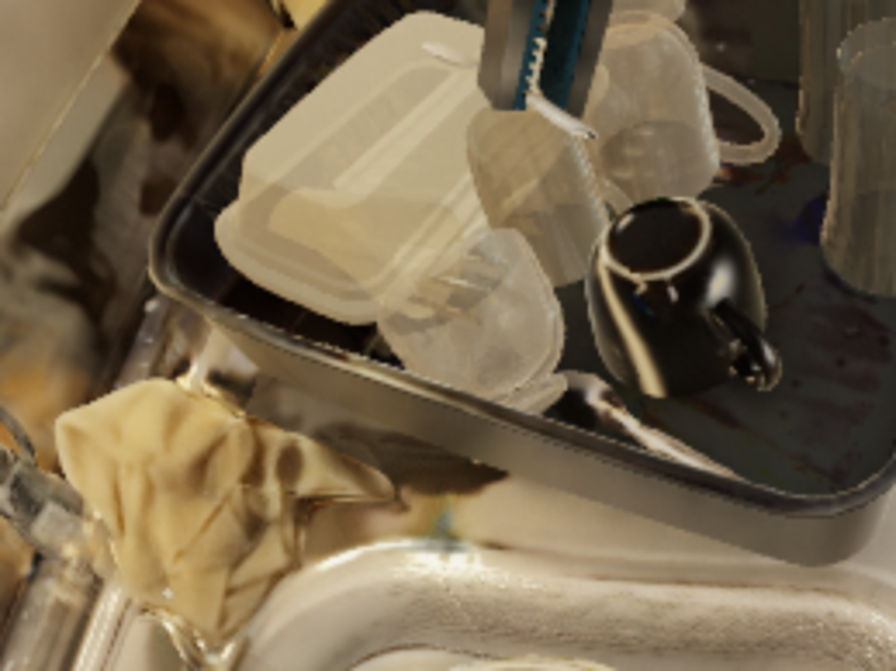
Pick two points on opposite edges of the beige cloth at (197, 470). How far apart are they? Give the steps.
Physical size ≈ 13.6 cm
Edge pixels: (124, 387), (290, 574)
Size in the image = √((290 − 124)² + (574 − 387)²) = 250 px
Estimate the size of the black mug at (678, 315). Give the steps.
Physical size ≈ 9.0 cm
Edge pixels: (650, 201), (698, 393)
Size in the image = √((698 − 650)² + (393 − 201)²) = 198 px
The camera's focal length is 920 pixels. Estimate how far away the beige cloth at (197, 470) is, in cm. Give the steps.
Depth = focal length × physical size ÷ size in the image = 920 × 13.6 ÷ 250 = 50.0 cm
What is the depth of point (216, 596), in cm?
45.0
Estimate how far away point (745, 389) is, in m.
0.393
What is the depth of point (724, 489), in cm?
29.0
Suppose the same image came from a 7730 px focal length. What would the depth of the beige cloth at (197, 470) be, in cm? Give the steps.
Depth = focal length × physical size ÷ size in the image = 7730 × 13.6 ÷ 250 = 420.5 cm
